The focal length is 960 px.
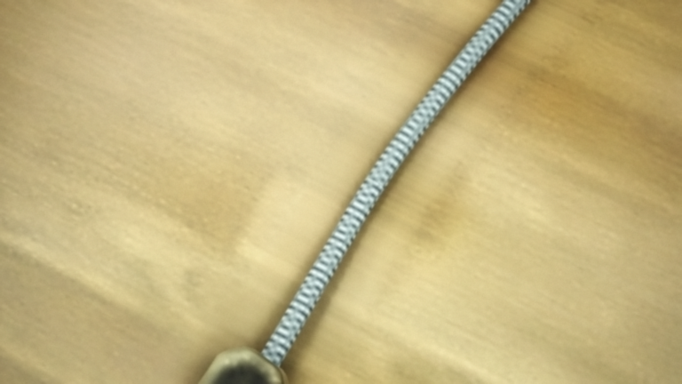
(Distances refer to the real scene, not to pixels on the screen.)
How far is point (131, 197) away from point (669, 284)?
153 millimetres

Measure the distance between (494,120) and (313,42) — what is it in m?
0.058

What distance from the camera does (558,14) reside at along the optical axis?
28.6 cm

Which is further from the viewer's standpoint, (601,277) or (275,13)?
(275,13)

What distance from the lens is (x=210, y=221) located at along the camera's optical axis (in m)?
0.274

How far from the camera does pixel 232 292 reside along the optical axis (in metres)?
0.269

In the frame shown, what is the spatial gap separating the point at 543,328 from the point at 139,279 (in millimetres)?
113

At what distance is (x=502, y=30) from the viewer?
0.280 m

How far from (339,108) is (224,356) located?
0.080m

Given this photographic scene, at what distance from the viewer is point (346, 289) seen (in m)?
0.268

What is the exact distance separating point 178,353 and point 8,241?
0.059 metres

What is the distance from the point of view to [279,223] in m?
0.273

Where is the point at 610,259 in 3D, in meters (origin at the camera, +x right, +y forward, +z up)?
(0.075, 0.268, -0.019)

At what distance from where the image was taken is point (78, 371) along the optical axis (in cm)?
26.5

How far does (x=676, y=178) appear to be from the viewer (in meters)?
0.273

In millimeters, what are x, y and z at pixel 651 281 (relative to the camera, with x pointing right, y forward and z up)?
(86, 266, -25)

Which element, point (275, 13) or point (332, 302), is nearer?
point (332, 302)

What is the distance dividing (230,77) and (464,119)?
0.070 meters

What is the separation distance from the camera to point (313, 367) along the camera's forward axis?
0.263 metres

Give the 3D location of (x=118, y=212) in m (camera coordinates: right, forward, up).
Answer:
(-0.064, 0.276, -0.006)

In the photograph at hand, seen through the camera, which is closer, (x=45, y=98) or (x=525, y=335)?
(x=525, y=335)
